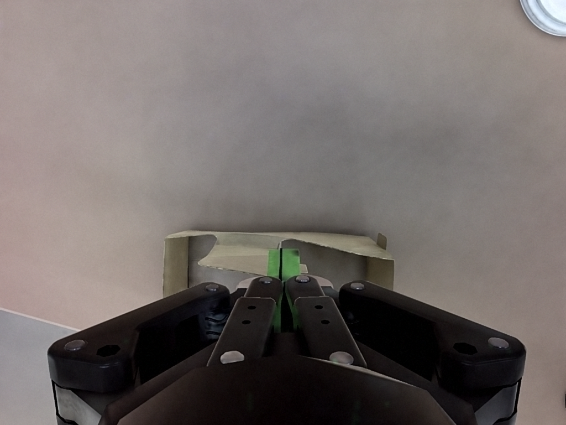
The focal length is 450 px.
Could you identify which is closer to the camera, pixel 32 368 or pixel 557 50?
pixel 557 50

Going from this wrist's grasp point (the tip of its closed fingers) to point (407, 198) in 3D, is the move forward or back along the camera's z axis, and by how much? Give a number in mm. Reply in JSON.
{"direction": "forward", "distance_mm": 215}

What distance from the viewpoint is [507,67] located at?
0.393m

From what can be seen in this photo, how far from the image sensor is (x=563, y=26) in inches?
14.82

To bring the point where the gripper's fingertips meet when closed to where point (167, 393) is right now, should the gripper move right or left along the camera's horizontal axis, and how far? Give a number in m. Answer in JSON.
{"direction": "left", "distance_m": 0.019}

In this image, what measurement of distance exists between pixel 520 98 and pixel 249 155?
0.247 meters

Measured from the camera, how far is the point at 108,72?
1.288 feet

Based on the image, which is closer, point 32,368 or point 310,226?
point 310,226

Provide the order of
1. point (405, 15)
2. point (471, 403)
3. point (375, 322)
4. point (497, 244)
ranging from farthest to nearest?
point (497, 244)
point (405, 15)
point (375, 322)
point (471, 403)

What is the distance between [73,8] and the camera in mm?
380

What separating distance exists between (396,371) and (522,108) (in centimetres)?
36.8

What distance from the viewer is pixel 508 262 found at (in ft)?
1.430

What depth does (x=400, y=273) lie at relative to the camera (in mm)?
438

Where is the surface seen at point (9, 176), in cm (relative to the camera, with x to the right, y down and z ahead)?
(-25.2, -3.3, 41.4)

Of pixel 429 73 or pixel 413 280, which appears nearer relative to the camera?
pixel 429 73

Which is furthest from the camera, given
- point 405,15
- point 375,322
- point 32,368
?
point 32,368

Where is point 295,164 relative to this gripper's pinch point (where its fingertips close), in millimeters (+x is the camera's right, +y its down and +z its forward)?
(11, -70, 207)

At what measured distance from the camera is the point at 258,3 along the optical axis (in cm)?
38.0

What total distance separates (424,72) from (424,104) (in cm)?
2.8

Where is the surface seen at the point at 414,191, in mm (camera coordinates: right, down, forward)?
(123, -20, 419)

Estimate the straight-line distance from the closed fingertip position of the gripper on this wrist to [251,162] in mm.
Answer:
220

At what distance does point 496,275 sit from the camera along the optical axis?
0.439 metres

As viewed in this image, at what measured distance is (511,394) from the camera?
0.115 meters

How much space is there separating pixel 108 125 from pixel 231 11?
14.7 centimetres

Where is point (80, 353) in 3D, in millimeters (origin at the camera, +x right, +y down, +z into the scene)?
(-51, 36, 114)

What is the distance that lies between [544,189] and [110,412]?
0.431 metres

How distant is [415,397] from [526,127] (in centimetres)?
40.4
